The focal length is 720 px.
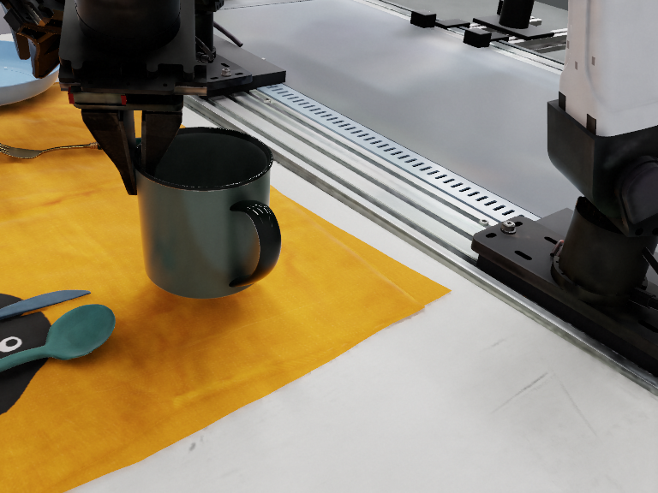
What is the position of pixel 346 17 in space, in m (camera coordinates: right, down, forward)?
(0.031, -0.401, 1.261)

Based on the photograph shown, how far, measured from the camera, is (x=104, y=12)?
0.380 metres

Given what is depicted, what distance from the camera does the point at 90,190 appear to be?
2.130 feet

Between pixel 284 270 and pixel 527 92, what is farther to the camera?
pixel 527 92

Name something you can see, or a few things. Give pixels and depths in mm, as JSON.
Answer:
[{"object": "teal spoon", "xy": [76, 338], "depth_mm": 470}, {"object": "blue knife", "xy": [19, 307], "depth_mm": 492}, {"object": "fork", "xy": [3, 147], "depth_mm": 687}, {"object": "dark green mug", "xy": [236, 246], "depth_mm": 466}]

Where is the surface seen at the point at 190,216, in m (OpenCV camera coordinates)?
(-0.085, -0.018, 0.445)

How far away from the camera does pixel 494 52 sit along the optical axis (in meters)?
1.153

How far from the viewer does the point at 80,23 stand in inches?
15.79

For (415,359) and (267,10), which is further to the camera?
(267,10)

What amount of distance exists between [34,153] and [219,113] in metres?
0.224

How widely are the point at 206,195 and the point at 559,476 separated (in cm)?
26.5

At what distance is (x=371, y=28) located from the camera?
1.212m

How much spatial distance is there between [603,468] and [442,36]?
921 mm

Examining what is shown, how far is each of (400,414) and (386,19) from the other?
0.971m

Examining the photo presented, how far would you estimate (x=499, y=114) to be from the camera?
91.5 centimetres

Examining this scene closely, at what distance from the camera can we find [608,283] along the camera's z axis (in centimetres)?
52.1

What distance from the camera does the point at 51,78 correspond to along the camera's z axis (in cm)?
80.8

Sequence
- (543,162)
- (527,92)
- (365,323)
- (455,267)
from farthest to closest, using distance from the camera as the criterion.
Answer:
(527,92) → (543,162) → (455,267) → (365,323)
